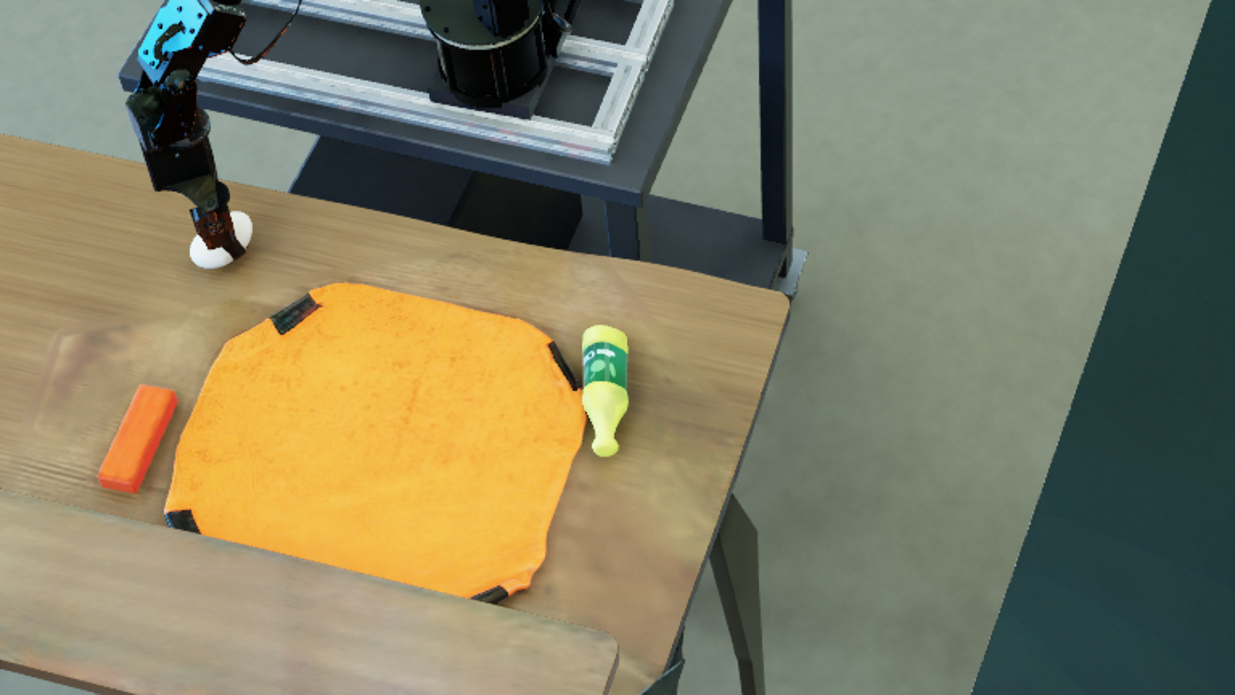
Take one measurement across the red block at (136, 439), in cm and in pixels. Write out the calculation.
Real size: about 8.8 cm
Edge pixels: (114, 488), (161, 387)
Apparent size = sqrt((161 - 114)^2 + (488 - 387)^2) = 111 px
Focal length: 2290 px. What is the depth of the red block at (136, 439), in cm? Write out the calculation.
Distance = focal length * real size / apparent size = 2290 * 8.8 / 111 = 181.5 cm
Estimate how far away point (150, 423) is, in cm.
171.8
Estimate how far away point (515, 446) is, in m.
1.701
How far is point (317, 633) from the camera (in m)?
1.475
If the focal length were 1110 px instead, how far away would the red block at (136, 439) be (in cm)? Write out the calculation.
Distance = focal length * real size / apparent size = 1110 * 8.8 / 111 = 88.0 cm
